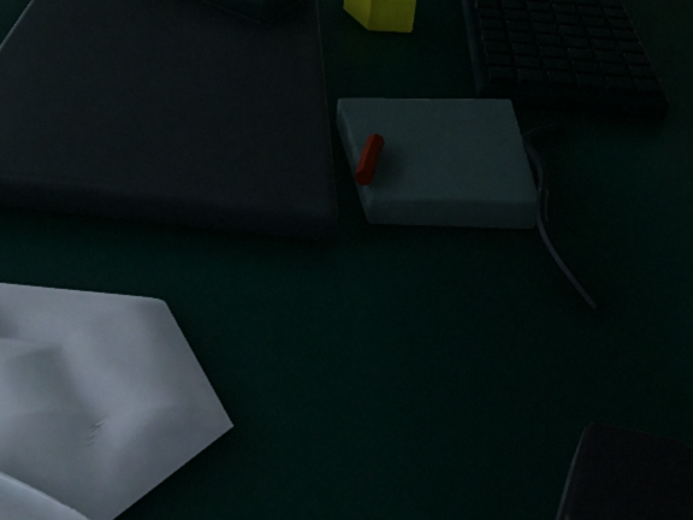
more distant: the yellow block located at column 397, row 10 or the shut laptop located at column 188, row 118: the yellow block
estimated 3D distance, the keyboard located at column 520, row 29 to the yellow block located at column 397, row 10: 3.5 inches
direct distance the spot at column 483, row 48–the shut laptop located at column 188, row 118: 9.1 inches
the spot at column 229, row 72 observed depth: 23.4 inches
